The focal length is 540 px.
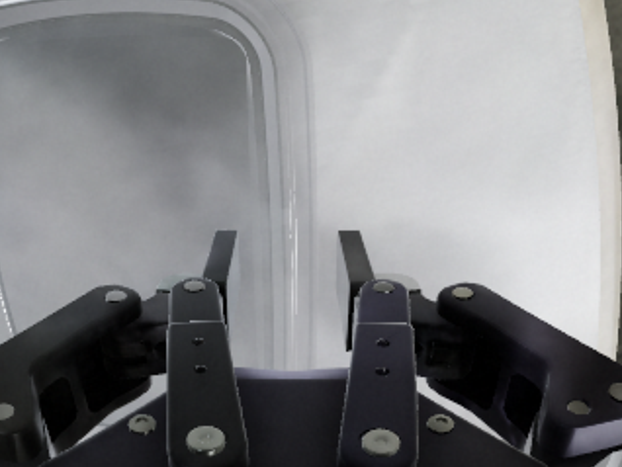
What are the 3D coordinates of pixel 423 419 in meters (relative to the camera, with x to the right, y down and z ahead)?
(0.019, 0.033, 0.091)

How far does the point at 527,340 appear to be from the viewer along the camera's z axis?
10.7cm

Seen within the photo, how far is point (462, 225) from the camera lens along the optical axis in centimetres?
20.2

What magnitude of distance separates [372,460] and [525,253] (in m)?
0.156

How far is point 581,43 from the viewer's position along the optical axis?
0.174 m

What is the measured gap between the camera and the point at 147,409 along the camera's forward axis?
0.298 ft

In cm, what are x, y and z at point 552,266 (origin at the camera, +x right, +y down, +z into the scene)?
(9.9, 1.7, 21.1)

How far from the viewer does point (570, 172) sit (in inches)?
7.65

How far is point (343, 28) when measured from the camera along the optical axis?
172 millimetres

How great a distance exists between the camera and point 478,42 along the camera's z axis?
0.572 ft

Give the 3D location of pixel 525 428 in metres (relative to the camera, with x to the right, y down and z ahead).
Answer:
(0.046, 0.045, 0.109)

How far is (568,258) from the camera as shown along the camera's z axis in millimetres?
210

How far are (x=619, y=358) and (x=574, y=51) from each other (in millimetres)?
1260

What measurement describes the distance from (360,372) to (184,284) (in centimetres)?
5.5

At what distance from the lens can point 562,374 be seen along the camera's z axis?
9.5 cm

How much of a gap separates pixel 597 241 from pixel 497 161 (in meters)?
0.061
